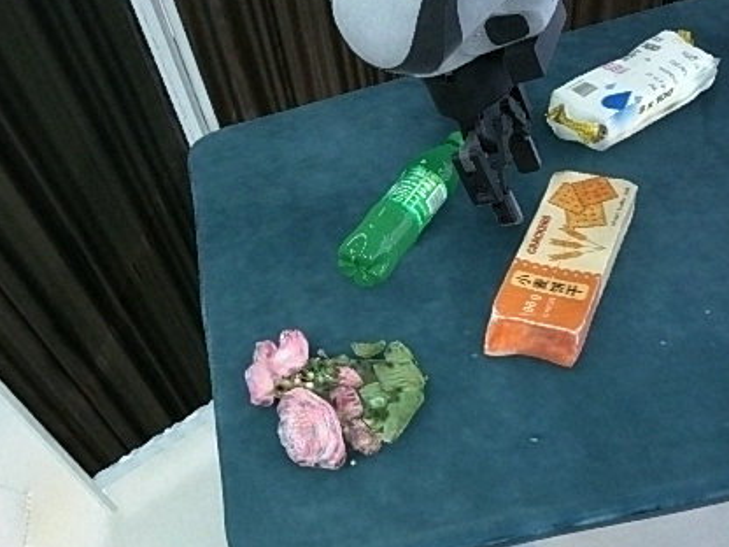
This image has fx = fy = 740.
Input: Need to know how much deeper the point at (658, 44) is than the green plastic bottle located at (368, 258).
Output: 6.8 inches
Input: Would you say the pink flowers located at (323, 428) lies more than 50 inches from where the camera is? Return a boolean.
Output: False
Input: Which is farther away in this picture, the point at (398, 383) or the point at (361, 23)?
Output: The point at (398, 383)
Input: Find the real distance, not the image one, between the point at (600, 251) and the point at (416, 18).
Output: 15.3 inches
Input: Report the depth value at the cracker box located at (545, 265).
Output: 30.2 inches
